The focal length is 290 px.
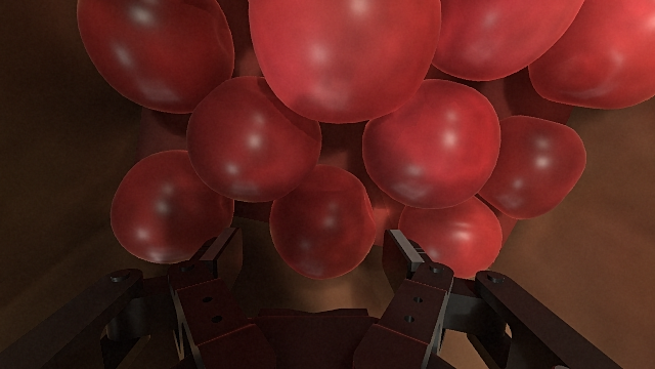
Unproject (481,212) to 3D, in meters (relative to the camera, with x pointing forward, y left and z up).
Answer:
(0.163, -0.086, -0.016)

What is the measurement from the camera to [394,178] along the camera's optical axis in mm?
142

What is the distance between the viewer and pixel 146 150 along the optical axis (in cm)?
19.9

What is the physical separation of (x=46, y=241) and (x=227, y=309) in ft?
0.45

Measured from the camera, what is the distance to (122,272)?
0.09 meters

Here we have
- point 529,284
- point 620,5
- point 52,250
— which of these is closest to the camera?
point 620,5

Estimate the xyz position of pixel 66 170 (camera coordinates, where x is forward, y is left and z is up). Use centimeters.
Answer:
(14.4, 12.9, 0.7)

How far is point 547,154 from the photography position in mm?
144

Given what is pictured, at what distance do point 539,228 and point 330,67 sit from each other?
0.614 feet

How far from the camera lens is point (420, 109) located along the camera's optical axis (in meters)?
0.13

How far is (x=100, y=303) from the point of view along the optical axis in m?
0.08

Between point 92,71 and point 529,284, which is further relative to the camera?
point 529,284

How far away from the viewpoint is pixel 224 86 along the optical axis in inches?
5.44

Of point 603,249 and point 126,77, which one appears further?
point 603,249

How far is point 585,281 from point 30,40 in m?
0.28

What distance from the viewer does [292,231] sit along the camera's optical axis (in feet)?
0.48

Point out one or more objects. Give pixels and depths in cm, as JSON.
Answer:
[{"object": "tomato", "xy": [329, 209], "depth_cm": 14.4}]

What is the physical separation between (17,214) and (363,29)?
0.16 metres
